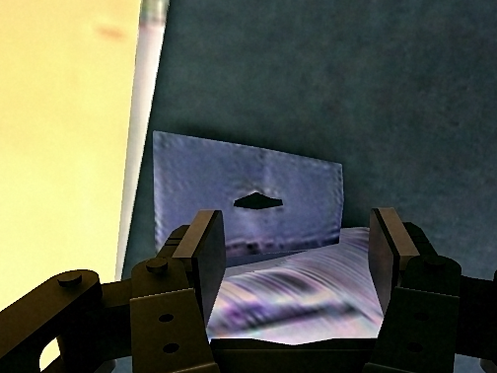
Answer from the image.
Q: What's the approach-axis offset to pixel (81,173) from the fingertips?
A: Around 6.5 cm.
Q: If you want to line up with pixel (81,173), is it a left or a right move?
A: Left.
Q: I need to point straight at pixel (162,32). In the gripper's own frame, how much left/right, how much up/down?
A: 5.9 cm left / 6.1 cm up.
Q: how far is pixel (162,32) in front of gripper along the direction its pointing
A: Around 8.3 cm.
